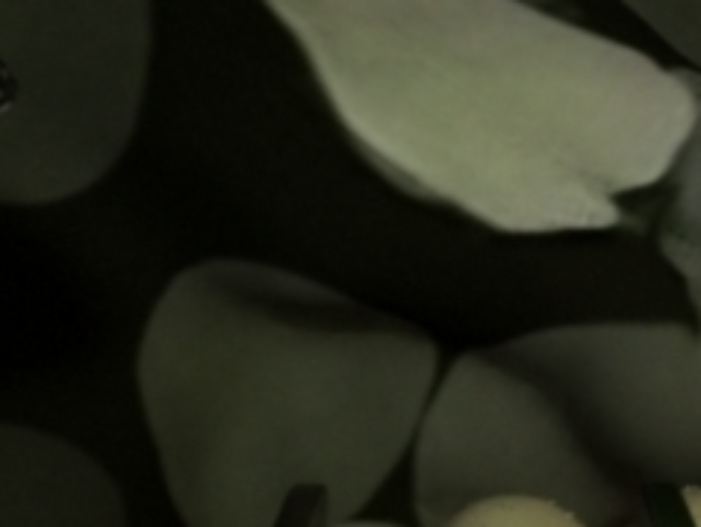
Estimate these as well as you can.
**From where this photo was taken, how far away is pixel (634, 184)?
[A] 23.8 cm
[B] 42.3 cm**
A

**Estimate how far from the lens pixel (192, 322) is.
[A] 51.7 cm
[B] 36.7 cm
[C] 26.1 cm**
C

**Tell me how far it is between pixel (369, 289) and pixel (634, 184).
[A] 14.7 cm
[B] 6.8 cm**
B

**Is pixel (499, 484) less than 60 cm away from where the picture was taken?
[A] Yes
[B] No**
A

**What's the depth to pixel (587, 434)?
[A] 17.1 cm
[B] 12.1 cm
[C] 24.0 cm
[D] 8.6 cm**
C

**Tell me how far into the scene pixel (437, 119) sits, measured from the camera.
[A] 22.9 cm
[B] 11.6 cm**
A

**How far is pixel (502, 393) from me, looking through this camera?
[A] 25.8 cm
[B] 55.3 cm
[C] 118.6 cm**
A

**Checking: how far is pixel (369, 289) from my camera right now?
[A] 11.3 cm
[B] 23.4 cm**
B

